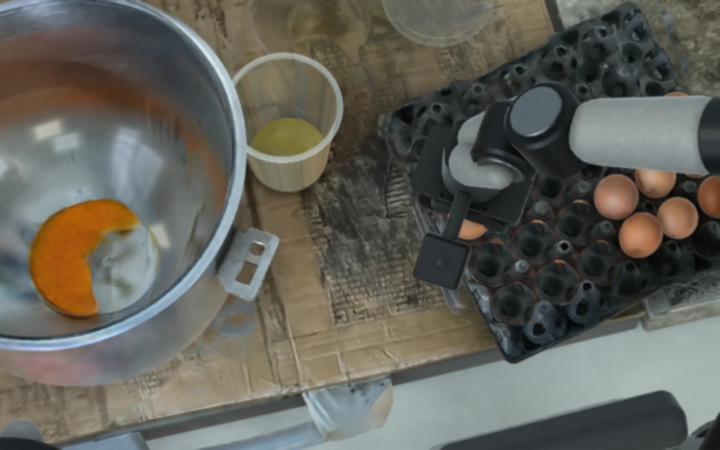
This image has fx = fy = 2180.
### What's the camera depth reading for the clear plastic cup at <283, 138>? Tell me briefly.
Looks like 2.13 m.

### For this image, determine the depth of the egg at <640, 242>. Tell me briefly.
Depth: 2.01 m.

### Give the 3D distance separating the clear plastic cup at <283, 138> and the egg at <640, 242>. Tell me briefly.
Just about 0.37 m.

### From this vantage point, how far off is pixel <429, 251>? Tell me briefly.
Close to 1.90 m.

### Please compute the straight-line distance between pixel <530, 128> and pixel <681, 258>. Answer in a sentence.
It comes to 0.34 m.

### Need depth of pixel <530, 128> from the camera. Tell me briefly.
Somewhere near 1.76 m.

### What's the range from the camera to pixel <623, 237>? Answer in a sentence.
It's roughly 2.02 m from the lens.

